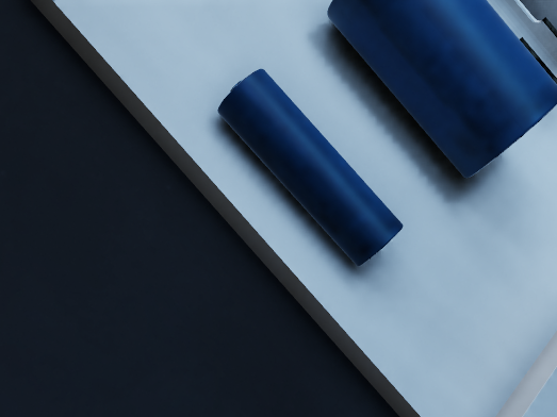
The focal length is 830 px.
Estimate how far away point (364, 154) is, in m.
0.22
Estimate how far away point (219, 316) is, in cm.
18.7
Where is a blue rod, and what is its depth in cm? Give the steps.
Pixel: (346, 226)
Edges: (235, 85), (382, 247)
Size in pixels = sqrt((382 - 235)**2 + (247 - 85)**2) = 219 px
Physical size ~ 5.0 cm
Distance from the camera = focal length * physical size / size in pixels = 830 * 5.0 / 219 = 18.9 cm
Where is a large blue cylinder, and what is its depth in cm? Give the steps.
Pixel: (455, 51)
Edges: (395, 95), (495, 10)
Size in pixels = sqrt((495 - 395)**2 + (95 - 10)**2) = 131 px
Physical size ~ 3.3 cm
Distance from the camera = focal length * physical size / size in pixels = 830 * 3.3 / 131 = 20.9 cm
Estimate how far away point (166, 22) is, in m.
0.20
